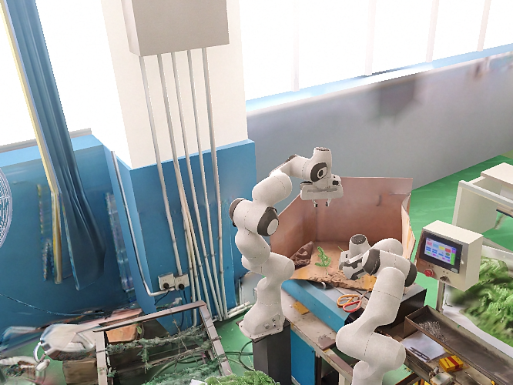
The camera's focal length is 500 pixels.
**How wide is the off-white control panel at <447, 245>? Round it.**
I'd say 0.3 metres.

**Say the depth of the off-white control panel at <447, 245>. Round it.**
Approximately 2.3 metres.

**Please compute the straight-line distance between the off-white control panel at <447, 245> and the long metal tray at <484, 356>. Round it.**
It's about 0.5 metres.

